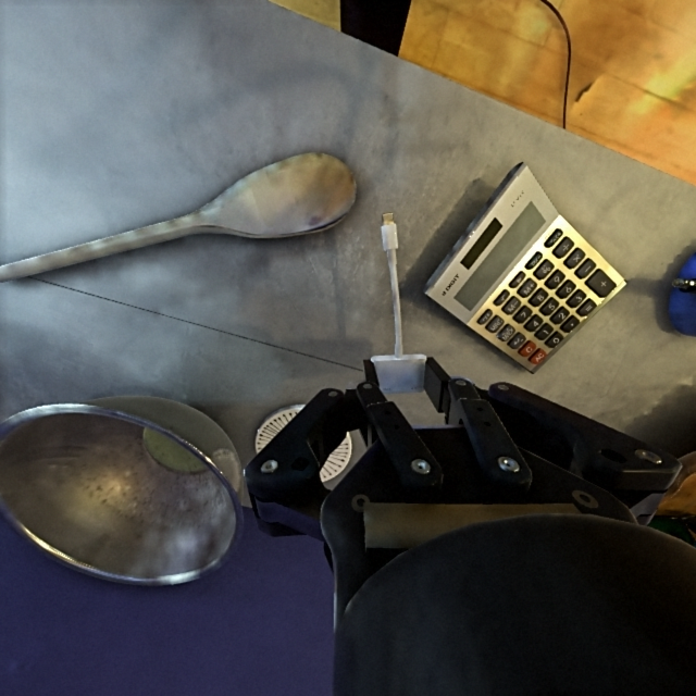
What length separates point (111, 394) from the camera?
23.8cm

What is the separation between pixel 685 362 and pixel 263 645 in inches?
19.03

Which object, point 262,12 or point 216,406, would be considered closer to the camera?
point 262,12

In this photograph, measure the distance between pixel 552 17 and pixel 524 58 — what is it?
0.343ft

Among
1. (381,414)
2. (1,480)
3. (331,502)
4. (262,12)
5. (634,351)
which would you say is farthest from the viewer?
(634,351)

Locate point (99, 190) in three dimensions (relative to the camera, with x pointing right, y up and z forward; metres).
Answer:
(-0.189, 0.120, 0.178)

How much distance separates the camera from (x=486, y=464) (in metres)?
0.068

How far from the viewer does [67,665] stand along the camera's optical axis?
0.182 meters

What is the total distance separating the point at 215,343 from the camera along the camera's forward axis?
8.64 inches

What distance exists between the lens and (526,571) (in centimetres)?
3.0

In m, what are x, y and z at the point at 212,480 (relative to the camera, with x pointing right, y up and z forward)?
(-0.155, -0.151, 0.267)

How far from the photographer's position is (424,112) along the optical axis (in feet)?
0.532

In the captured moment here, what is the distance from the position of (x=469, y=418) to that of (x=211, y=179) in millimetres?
230

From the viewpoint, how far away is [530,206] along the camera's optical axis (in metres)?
0.163

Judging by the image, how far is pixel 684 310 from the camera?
19.8cm

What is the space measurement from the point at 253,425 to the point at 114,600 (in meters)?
0.194

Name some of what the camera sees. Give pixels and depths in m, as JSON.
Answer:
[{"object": "grey calculator", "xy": [534, 258], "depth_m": 0.179}, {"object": "metal bowl", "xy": [178, 485], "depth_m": 0.270}, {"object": "white adapter", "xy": [392, 368], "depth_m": 0.158}, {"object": "wooden spoon", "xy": [245, 212], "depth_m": 0.175}]

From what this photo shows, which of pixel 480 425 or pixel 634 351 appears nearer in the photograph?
pixel 480 425
